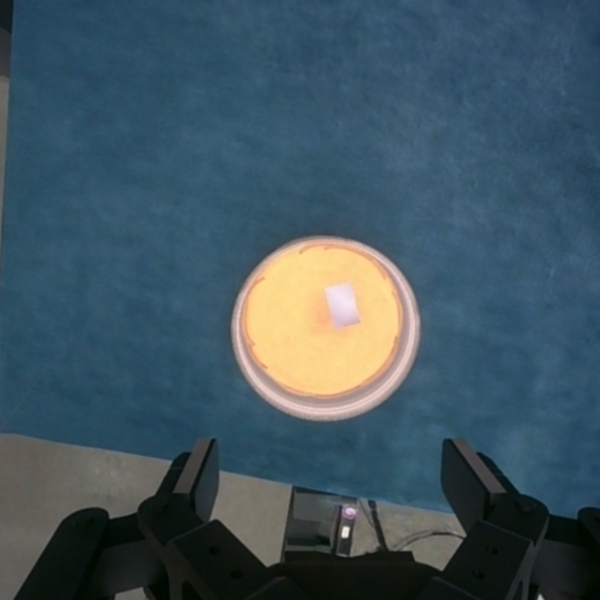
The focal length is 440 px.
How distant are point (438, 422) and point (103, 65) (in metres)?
0.284

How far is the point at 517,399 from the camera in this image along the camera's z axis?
0.890 ft

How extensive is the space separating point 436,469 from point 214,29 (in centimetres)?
29.0

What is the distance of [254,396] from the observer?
270mm

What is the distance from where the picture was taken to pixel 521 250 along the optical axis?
256mm

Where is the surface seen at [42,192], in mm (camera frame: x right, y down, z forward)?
(-147, -61, 249)

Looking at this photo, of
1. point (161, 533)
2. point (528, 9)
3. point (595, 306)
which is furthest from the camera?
point (595, 306)

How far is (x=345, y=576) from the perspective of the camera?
97 millimetres

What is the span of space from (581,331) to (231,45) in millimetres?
261

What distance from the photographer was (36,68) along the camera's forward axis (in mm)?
238

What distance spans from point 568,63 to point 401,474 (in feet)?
0.843

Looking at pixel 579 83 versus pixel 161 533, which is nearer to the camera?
pixel 161 533

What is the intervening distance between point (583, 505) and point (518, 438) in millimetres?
67

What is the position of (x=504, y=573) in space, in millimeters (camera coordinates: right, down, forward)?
(42, 57, 90)

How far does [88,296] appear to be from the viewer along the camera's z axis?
259 mm

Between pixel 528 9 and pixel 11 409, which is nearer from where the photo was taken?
pixel 528 9

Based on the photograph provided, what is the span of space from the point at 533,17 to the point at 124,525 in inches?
11.76

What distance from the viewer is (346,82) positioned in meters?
0.241

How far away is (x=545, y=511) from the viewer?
118mm

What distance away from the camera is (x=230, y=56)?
23.8 cm

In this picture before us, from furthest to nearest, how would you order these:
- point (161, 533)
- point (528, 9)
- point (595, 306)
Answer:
point (595, 306) > point (528, 9) > point (161, 533)

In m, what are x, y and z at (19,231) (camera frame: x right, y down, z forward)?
(-0.163, -0.040, 0.252)
